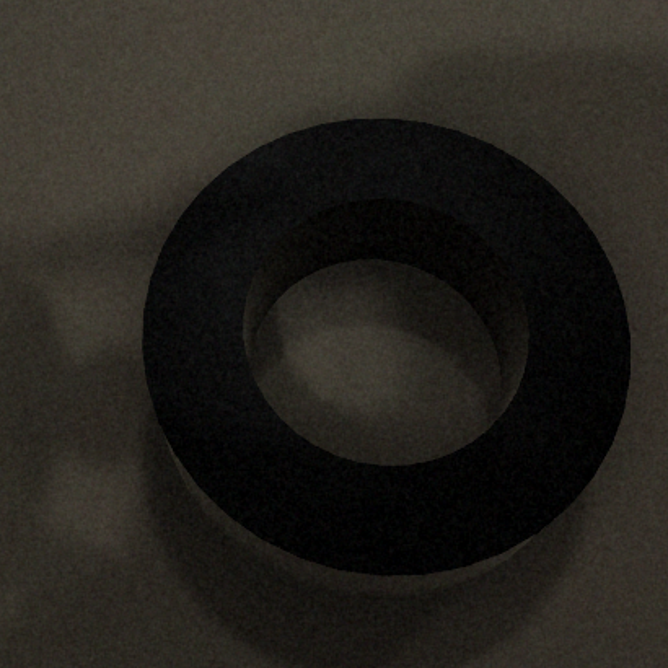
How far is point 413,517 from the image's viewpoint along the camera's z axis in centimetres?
11.7

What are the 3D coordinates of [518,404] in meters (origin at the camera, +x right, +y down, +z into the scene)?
(0.021, 0.008, 0.123)

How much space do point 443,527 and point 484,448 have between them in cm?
1.0

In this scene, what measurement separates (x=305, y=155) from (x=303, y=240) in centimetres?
1.1

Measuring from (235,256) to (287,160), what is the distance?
0.015m

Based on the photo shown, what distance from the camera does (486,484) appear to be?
0.119 metres

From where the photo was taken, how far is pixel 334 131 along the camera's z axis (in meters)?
0.135

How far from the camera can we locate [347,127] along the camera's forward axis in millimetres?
135

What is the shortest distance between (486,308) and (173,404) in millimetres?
46

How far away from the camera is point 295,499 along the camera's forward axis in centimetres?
11.8

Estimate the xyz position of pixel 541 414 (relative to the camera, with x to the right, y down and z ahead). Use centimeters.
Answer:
(2.4, 0.9, 12.2)

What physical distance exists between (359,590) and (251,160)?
55 millimetres

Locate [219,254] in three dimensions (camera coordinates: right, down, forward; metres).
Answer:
(-0.014, -0.010, 0.128)

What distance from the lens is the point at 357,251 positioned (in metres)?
0.146

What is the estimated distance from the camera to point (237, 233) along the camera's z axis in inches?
5.08

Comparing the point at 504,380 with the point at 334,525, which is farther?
the point at 504,380

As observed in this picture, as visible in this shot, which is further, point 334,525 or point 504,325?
point 504,325

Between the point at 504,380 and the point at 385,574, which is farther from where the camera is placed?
the point at 504,380

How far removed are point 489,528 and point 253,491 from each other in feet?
0.086

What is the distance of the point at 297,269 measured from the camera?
143 mm

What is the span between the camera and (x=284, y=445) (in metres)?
0.120
